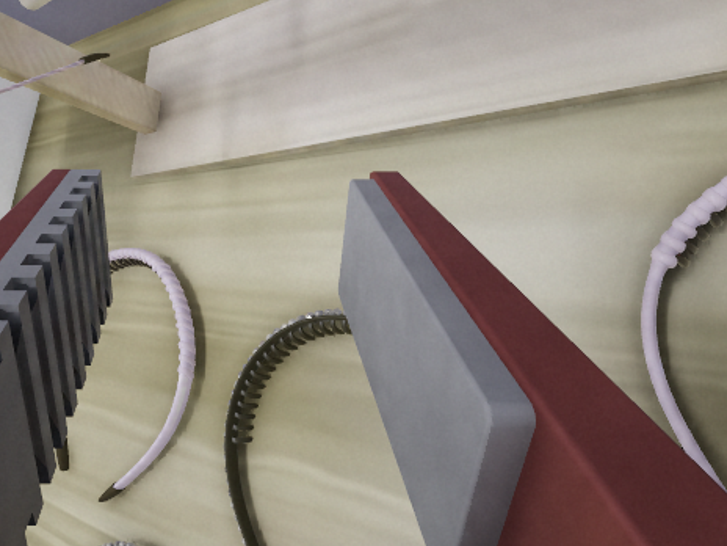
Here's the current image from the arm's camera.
Operator: Find the distance between the black headband at 243,526 and the camera. Answer in inches.
Robot: 10.0 inches.
Operator: Which one is closer up, the spot at pixel 406,201 or the spot at pixel 350,69?
Robot: Pretty sure it's the spot at pixel 406,201.
Operator: How far is the spot at pixel 71,76 from where the picture was taken, in inches?
Robot: 10.2 inches, roughly.
Operator: Which is the more distant of the spot at pixel 408,85 and the spot at pixel 422,411?
Robot: That's the spot at pixel 408,85.
Operator: Say the depth of the spot at pixel 97,294. Answer in inches.
Robot: 2.5 inches, roughly.
Operator: What is the depth value of the spot at pixel 624,19, in inches?
Robot: About 8.7 inches.
